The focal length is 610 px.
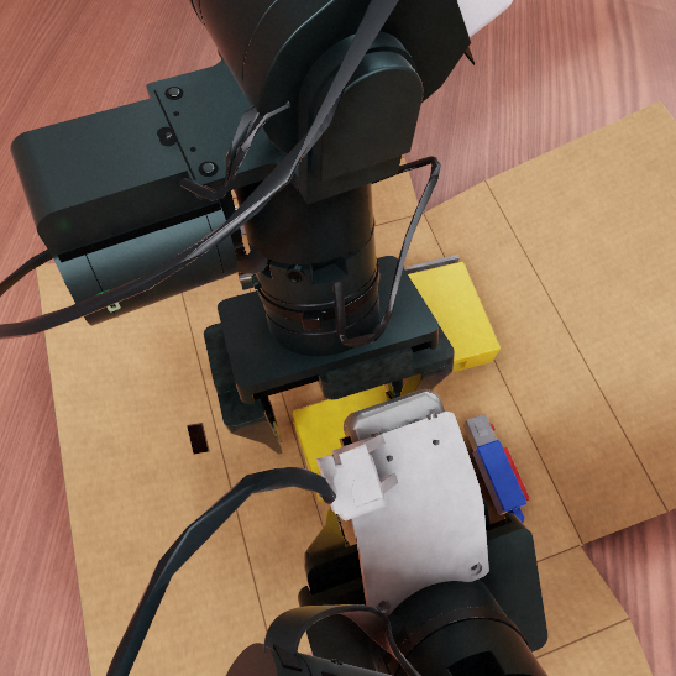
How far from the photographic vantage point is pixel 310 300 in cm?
26.5

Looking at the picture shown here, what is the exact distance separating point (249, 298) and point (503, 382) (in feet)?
0.640

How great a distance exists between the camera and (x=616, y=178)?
426 millimetres

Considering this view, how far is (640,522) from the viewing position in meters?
0.384

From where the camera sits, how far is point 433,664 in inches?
8.40

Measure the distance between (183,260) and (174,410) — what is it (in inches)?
9.37

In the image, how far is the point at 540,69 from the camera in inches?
21.80

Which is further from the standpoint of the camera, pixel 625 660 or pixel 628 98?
pixel 628 98

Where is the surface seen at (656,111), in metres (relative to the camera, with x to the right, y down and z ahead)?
(0.230, -0.163, 0.427)

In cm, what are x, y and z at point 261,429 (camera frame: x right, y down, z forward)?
(-3.9, 4.6, 31.2)

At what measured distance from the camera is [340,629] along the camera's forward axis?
0.250 m

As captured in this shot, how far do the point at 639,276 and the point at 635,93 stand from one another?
24.2cm

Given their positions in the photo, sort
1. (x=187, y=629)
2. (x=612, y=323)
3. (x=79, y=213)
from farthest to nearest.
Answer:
1. (x=612, y=323)
2. (x=187, y=629)
3. (x=79, y=213)

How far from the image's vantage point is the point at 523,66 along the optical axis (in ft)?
1.822

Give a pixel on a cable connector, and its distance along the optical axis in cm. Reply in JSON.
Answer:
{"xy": [487, 450], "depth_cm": 38.0}

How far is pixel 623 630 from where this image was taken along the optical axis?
13.21 inches

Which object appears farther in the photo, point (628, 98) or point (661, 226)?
point (628, 98)

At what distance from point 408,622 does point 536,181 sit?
335 millimetres
